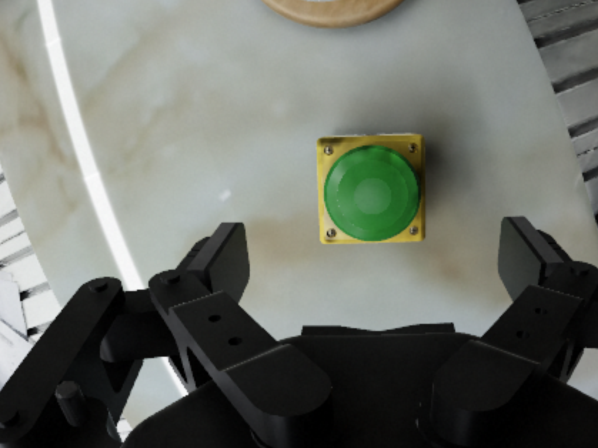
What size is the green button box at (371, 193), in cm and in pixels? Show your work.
Physical span ~ 6.9 cm
Endpoints: (371, 134), (371, 242)
Span in the image = 242 - 134 = 108 px
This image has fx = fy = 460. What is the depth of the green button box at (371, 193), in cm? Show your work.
Distance from the camera = focal length * physical span / span in the image = 460 * 6.9 / 108 = 29.4 cm
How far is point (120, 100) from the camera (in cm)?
35.7
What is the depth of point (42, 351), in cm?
7.3
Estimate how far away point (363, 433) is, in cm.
6.1
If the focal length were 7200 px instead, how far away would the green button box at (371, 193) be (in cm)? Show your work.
Distance from the camera = focal length * physical span / span in the image = 7200 * 6.9 / 108 = 460.0 cm
